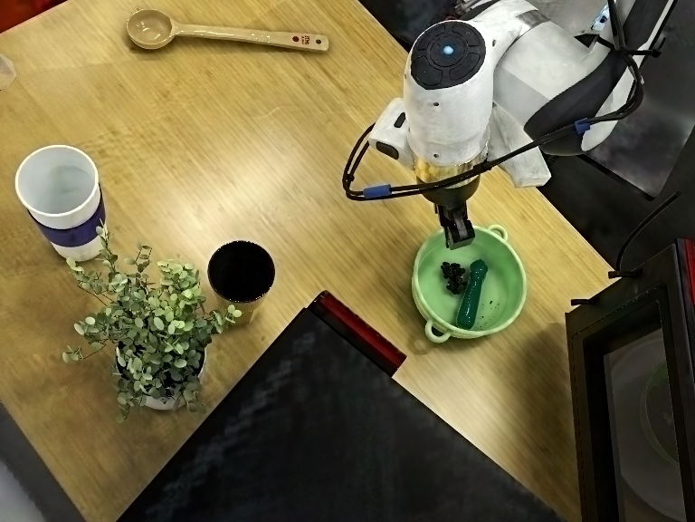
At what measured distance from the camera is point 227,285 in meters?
0.95

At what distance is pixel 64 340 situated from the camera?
92.4 cm

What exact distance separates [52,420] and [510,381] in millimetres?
585

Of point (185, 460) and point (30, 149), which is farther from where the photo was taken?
point (30, 149)

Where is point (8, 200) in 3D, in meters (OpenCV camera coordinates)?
(-0.447, -0.079, 0.979)

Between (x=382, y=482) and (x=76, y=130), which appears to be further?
(x=76, y=130)

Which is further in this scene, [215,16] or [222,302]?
[215,16]

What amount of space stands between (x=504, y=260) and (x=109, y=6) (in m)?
0.70

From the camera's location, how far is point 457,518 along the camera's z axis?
2.087 ft

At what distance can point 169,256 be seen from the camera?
98.6 centimetres

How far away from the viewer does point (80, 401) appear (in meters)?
0.90

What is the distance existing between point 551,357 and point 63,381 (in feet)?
2.09

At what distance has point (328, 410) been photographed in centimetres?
65.4

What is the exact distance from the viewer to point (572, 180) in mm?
2126

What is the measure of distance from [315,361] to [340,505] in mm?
125

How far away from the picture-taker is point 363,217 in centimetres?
105.4

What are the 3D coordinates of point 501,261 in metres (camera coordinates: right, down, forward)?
(0.215, 0.001, 1.032)
